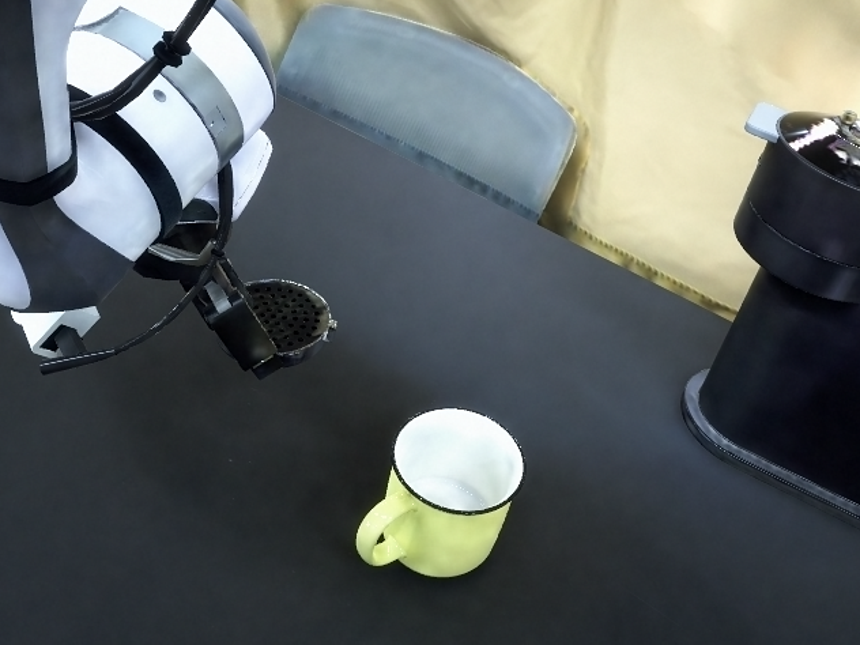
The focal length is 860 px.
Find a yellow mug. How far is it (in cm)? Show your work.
Location: (448, 447)
Edge pixels: (416, 571), (477, 411)
Size in pixels = √((477 − 416)² + (571 − 411)²) = 171 px
True size ≈ 11.9 cm
Distance from the camera = focal length × true size ÷ size in pixels = 860 × 11.9 ÷ 171 = 59.8 cm
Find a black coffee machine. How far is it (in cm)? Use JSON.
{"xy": [853, 402], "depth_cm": 71.0}
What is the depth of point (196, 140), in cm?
41.1
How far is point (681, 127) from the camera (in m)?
1.04
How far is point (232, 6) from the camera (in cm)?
43.5
